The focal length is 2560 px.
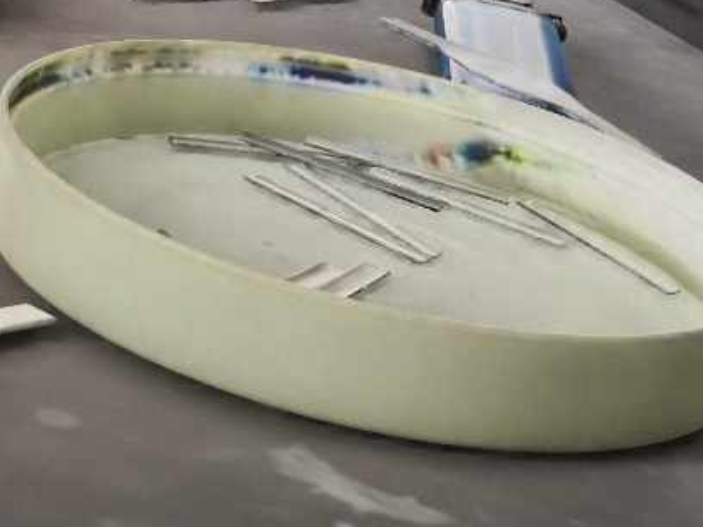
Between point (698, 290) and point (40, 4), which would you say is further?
point (40, 4)

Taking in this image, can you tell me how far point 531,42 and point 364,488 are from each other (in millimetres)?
186

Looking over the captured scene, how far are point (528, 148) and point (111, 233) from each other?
0.344 ft

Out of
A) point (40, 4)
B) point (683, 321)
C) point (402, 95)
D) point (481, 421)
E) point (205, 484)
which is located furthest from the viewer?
point (40, 4)

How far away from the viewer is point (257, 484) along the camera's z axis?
0.28 m

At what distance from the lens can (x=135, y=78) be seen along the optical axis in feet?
1.24

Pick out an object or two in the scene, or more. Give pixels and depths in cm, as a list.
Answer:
- silver strip [311,207]: 36.5 cm

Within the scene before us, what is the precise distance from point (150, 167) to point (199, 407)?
7.6 cm

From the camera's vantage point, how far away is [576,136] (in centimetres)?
38.8

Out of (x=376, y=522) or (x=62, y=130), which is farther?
(x=62, y=130)

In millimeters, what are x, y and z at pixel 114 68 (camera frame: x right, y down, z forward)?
(-35, -29, 373)

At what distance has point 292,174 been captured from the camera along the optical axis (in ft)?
1.24

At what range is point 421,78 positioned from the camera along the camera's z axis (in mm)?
394

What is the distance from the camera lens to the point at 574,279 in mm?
363

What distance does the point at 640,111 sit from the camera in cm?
47.0

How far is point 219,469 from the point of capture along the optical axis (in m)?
0.28

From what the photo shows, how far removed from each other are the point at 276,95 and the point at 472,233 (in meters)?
0.04

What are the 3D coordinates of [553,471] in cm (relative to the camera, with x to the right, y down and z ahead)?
(2.4, 2.5, 30.4)
